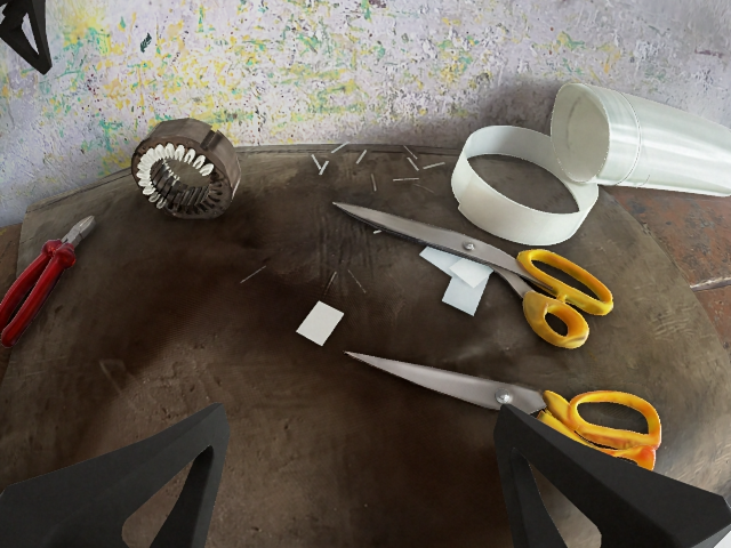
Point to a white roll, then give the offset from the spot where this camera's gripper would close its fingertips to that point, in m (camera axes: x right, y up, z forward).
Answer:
(591, 118), offset (0.280, 0.240, 0.253)

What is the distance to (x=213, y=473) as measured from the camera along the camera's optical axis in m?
0.093

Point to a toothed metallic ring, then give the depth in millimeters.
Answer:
(222,156), 270 millimeters

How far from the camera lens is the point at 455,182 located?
34.4 cm

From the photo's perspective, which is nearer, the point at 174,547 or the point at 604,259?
the point at 174,547

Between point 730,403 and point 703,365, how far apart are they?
0.052 m

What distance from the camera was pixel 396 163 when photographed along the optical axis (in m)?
0.375

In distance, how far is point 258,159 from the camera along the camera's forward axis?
382 mm

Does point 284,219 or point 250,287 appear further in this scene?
point 284,219

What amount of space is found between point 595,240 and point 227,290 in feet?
1.137

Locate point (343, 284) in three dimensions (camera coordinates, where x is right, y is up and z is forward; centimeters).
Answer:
(-1.7, -0.8, 28.2)

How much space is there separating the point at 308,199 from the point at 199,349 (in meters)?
0.173

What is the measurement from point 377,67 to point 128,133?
30.5 centimetres

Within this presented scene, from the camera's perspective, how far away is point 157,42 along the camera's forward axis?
0.277m

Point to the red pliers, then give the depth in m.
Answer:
(61,256), 0.275 m

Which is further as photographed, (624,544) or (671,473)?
(671,473)

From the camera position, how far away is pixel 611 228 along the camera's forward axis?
0.325 metres

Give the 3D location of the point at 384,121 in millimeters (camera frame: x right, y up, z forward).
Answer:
(21, 174, 390)

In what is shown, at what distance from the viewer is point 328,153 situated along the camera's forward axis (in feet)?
1.267

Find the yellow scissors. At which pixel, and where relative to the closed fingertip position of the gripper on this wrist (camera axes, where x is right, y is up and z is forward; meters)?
(446, 242), offset (0.069, 0.074, 0.189)

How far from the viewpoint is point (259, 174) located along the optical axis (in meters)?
0.366
